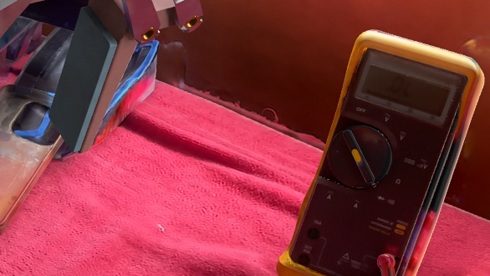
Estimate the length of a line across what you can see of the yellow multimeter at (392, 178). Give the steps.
Actual size ≈ 8.4 cm
Opposite edges: (322, 153), (444, 197)
Size in the image = sqrt((444 - 322)^2 + (197 - 153)^2) = 130 px
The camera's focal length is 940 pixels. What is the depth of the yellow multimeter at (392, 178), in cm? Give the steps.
Depth = focal length * actual size / size in the image = 940 * 8.4 / 130 = 60.7 cm
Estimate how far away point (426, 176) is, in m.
0.61
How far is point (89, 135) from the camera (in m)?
0.35
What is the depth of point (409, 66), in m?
0.63
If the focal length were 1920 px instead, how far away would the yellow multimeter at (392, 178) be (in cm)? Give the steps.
Depth = focal length * actual size / size in the image = 1920 * 8.4 / 130 = 124.1 cm
